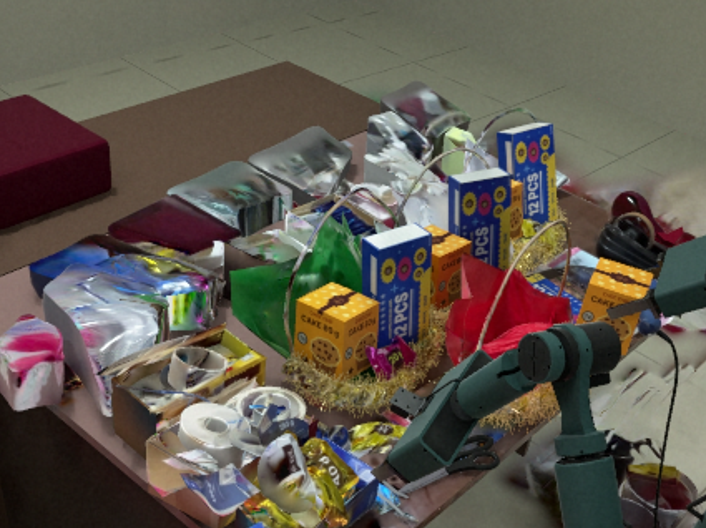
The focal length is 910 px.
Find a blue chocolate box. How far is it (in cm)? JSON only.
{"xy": [539, 175], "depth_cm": 168.9}
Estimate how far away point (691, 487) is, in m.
2.130
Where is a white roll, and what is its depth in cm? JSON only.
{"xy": [205, 417], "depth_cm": 114.3}
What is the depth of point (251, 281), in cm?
130.5
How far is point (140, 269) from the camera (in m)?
1.435
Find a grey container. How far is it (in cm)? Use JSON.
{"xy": [228, 195], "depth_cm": 168.3}
